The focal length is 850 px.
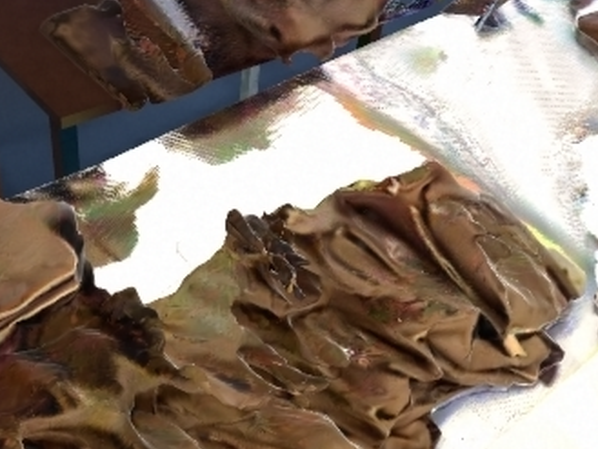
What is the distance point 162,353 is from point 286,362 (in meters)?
0.172

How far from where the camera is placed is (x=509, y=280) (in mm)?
1420

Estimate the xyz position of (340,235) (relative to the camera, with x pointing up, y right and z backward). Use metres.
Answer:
(-0.018, 0.071, -1.431)

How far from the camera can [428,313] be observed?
1.283 meters

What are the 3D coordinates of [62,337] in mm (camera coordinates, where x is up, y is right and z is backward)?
(-157, -329, -1219)

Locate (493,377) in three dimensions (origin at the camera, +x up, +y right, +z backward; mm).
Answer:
(-240, 307, -1332)

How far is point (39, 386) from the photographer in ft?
3.615

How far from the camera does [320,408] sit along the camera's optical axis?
1.239m

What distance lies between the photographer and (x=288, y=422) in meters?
1.132

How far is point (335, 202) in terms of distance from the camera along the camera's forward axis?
1475 mm

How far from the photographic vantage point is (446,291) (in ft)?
4.384

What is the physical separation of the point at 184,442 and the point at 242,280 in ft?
0.969

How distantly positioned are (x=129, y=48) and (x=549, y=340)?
1.104 m

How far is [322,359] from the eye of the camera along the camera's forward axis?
1247mm

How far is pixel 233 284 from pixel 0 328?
0.327 metres

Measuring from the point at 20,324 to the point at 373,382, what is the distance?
50.2 centimetres

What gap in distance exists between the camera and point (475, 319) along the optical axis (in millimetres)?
1281
